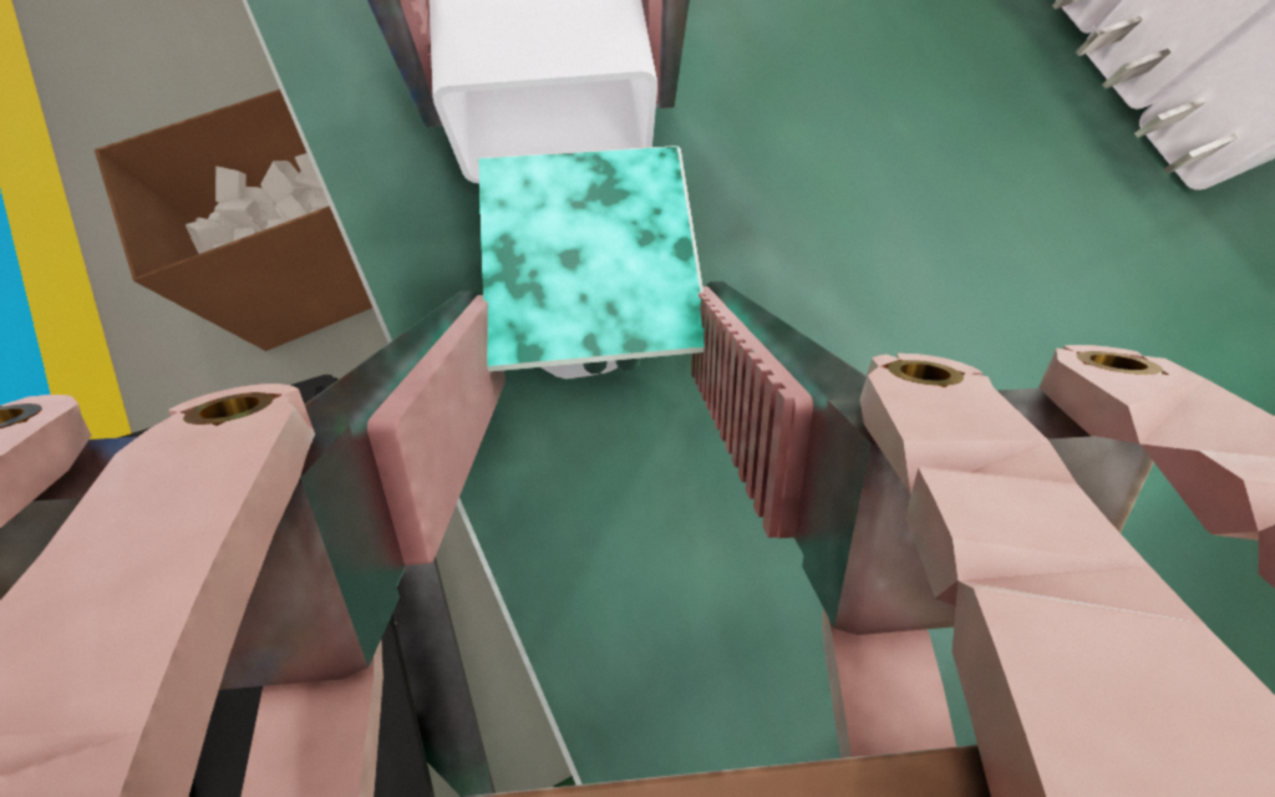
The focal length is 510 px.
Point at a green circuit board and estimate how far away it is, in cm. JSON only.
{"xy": [604, 229], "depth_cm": 10.2}
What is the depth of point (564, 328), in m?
0.096
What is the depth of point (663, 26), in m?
0.113
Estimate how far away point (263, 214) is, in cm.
79.5
